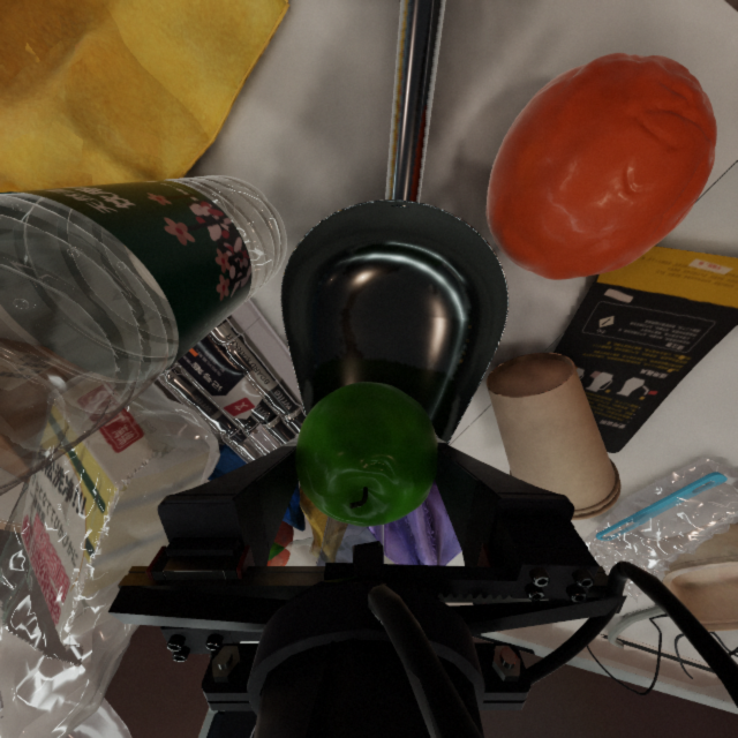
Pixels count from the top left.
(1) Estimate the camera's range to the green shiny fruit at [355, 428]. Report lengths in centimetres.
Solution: It's about 14.0 cm away.
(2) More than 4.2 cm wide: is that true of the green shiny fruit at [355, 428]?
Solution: Yep.
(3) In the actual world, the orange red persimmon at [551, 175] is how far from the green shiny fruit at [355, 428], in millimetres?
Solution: They're about 125 mm apart.
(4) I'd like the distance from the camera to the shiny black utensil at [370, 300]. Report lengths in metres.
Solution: It's 0.199 m away.
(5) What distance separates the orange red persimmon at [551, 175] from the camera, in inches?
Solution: I'd estimate 4.0 in.
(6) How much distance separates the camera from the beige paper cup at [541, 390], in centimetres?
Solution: That's 18.2 cm.
